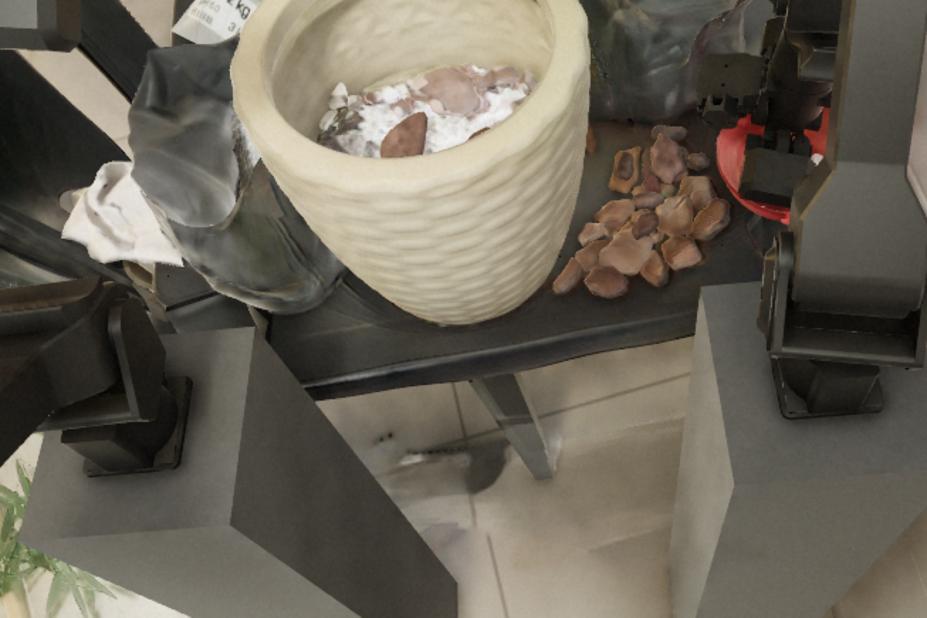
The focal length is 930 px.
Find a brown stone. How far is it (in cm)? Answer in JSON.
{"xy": [456, 88], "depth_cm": 83.4}
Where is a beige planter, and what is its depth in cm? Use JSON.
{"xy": [374, 212], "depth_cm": 62.8}
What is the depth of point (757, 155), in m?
0.81
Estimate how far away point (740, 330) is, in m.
0.63
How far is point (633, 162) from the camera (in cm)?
92.7
